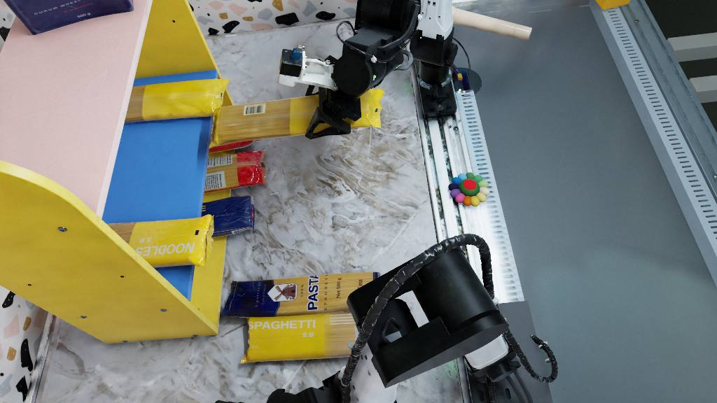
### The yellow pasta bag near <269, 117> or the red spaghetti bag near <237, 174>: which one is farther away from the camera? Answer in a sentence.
Of the yellow pasta bag near <269, 117> and the red spaghetti bag near <237, 174>, the more remote from the camera is the red spaghetti bag.

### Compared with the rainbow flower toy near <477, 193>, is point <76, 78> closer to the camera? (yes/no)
yes

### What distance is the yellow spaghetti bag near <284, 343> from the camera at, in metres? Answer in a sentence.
The estimated depth of the yellow spaghetti bag near <284, 343> from the camera is 0.865 meters.

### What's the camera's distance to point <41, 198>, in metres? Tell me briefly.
From the lens, point <41, 198> is about 0.515 meters away.

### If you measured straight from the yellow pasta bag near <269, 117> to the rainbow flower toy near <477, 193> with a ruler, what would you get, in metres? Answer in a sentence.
Going straight from the yellow pasta bag near <269, 117> to the rainbow flower toy near <477, 193> covers 0.408 meters.

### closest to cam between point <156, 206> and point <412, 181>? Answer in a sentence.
Between point <412, 181> and point <156, 206>, the nearer to the camera turns out to be point <156, 206>.

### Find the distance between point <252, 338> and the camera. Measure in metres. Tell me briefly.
Looking through the camera, point <252, 338> is about 0.875 meters away.

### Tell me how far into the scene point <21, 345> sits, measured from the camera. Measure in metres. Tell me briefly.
Looking through the camera, point <21, 345> is about 0.915 meters away.

